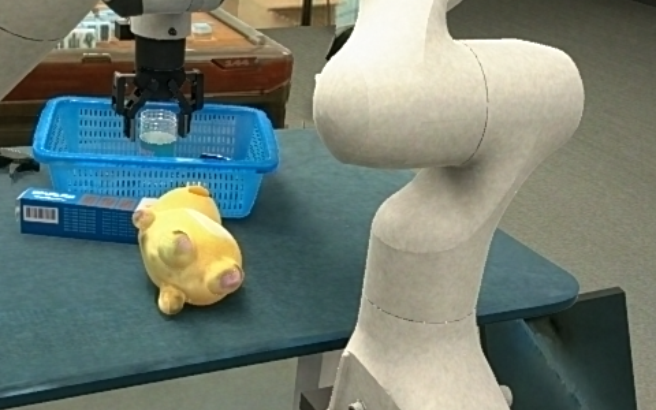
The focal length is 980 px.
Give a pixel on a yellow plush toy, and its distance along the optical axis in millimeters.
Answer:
[178, 226], 1160 millimeters

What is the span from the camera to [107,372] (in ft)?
3.419

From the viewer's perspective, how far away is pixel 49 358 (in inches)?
41.46

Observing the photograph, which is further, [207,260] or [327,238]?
[327,238]

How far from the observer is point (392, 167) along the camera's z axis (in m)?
0.840

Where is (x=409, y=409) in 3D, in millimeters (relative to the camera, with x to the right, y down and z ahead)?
(74, 187, 891)

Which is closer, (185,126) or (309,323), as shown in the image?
(309,323)

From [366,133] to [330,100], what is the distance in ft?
0.140

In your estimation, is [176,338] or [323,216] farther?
[323,216]

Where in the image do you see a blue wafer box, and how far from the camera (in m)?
(56, 211), 1.315 m

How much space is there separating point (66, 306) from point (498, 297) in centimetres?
55.9

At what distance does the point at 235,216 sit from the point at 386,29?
66.4cm

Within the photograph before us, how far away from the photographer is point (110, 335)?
1111 mm

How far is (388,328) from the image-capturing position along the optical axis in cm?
91.5

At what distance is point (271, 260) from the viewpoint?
133.6 centimetres

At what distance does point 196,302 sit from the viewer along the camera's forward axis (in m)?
1.183

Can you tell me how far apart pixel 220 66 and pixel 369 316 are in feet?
4.677

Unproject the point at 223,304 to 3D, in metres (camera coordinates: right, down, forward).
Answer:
(-0.130, 0.123, 1.208)

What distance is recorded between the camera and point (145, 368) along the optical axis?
106.1cm
